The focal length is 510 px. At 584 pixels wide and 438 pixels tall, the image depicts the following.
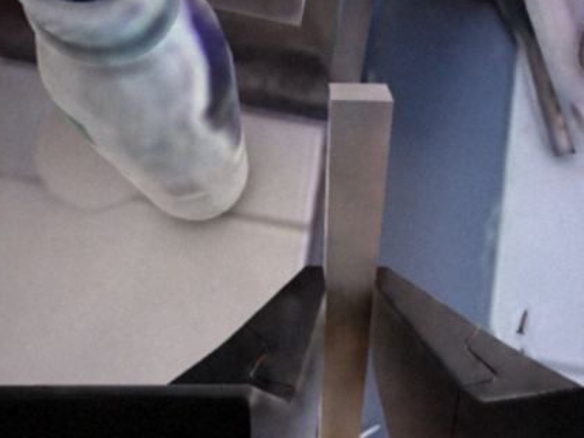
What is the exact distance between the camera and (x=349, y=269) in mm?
96

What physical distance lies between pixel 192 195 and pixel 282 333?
179 mm

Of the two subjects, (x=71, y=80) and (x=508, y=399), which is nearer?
(x=508, y=399)

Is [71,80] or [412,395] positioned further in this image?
[71,80]

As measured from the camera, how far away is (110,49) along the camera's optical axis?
0.13 meters

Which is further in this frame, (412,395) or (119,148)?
(119,148)

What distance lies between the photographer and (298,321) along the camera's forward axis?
77 millimetres

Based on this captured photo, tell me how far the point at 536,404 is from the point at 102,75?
136 millimetres

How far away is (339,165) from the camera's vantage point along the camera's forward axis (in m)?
0.09

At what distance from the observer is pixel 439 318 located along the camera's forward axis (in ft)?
0.26

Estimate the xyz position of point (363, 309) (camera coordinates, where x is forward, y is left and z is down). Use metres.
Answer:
(0.101, -0.014, 0.018)

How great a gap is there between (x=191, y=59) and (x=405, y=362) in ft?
0.37

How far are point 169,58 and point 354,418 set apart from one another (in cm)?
10.8

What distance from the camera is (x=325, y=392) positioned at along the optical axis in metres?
0.11

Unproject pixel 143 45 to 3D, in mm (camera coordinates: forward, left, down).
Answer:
(137, 38, -45)

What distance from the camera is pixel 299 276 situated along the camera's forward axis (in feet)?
0.32

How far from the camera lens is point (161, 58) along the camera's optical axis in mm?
146
